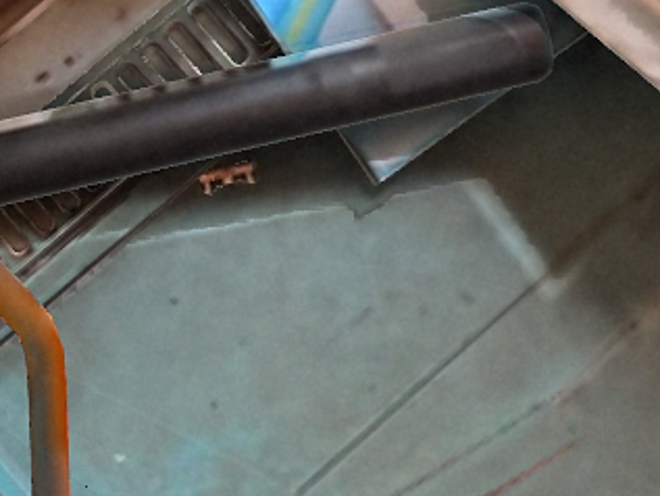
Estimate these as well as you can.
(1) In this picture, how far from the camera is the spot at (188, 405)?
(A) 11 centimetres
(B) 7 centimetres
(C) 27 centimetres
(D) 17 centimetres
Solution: (C) 27 centimetres
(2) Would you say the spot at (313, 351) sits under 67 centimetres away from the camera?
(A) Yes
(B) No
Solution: (A) Yes
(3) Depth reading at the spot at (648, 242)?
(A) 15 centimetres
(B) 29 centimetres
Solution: (B) 29 centimetres
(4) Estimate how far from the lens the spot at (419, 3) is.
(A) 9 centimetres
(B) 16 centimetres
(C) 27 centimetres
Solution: (C) 27 centimetres
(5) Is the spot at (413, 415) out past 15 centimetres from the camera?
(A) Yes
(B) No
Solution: (A) Yes
